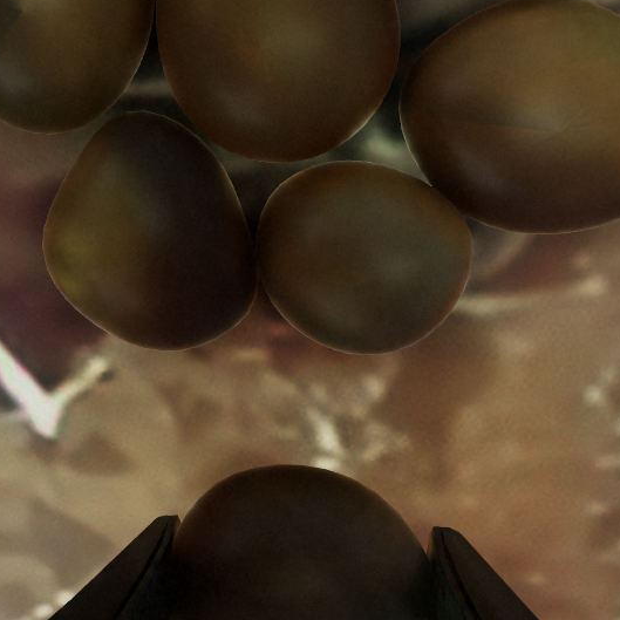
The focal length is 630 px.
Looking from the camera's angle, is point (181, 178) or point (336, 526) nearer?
point (336, 526)

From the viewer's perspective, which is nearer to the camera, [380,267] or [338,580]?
[338,580]

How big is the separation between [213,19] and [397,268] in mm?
45

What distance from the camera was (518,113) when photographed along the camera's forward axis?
93mm

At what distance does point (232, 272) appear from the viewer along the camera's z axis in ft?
0.356

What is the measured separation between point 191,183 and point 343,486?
5.2 cm

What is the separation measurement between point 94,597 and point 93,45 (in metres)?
0.074

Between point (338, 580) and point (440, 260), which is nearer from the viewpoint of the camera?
point (338, 580)

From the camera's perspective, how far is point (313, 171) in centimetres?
10.7

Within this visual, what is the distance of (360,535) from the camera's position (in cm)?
7.8

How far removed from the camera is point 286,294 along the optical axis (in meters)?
0.109

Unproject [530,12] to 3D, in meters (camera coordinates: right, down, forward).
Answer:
(0.031, -0.043, 0.093)

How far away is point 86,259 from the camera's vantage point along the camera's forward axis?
3.99 inches

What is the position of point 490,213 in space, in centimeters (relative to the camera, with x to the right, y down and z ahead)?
(2.9, -1.6, 10.4)

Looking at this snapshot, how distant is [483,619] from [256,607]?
27 mm

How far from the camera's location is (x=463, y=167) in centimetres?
9.9

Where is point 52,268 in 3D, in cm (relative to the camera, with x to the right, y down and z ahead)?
(-4.4, -0.7, 10.6)

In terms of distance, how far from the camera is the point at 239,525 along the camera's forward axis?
77mm

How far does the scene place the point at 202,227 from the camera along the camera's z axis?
0.335ft

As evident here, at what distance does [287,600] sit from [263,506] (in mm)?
11
